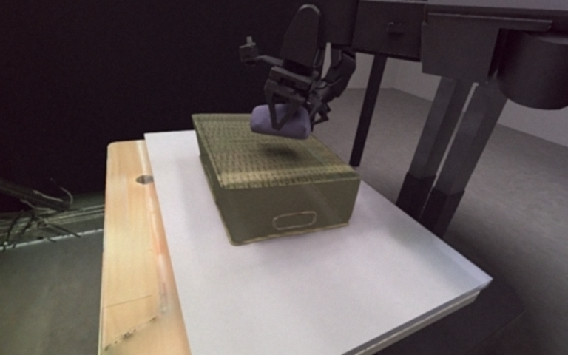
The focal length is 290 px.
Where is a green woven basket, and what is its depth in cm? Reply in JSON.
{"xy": [286, 177], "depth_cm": 50.9}
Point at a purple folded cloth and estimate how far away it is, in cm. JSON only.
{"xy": [260, 121], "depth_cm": 52.7}
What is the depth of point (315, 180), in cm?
51.3
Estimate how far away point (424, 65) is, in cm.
37.2
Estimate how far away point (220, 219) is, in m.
0.580
